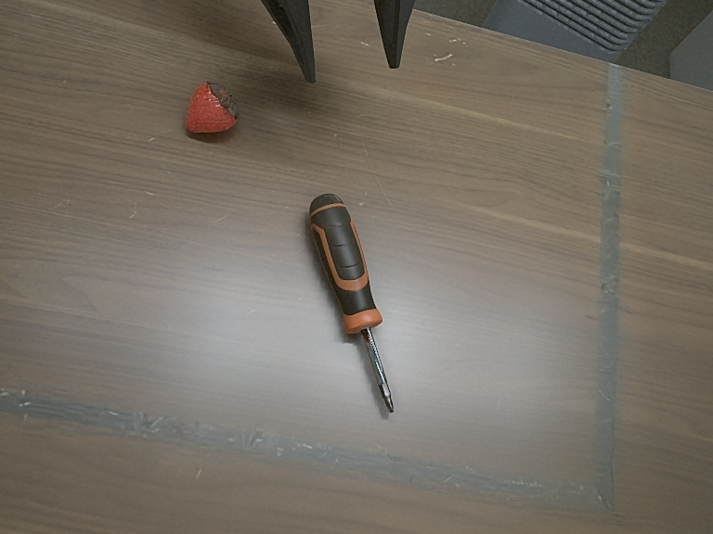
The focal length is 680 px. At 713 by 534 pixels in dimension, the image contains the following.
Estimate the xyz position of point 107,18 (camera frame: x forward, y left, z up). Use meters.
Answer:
(0.640, 0.235, 0.235)

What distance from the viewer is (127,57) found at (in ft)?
2.067

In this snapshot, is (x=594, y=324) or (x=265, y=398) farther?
(x=594, y=324)

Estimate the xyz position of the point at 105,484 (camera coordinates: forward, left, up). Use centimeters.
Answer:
(50.3, 18.6, -16.1)

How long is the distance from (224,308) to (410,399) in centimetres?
17.4

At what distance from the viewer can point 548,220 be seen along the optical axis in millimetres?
660

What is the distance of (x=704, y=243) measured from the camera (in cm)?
68.8

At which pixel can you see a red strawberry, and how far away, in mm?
(207, 105), 585 mm

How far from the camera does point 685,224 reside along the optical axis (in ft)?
2.268

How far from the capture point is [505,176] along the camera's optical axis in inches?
26.29

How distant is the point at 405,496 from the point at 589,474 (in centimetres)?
16.4

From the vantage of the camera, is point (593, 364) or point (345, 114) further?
point (345, 114)

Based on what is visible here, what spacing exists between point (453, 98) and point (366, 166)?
0.126m

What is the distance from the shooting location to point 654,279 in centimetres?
66.1

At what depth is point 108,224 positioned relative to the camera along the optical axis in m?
0.572

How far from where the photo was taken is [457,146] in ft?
2.194

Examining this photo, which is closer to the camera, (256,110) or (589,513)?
(589,513)

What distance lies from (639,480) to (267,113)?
1.531ft
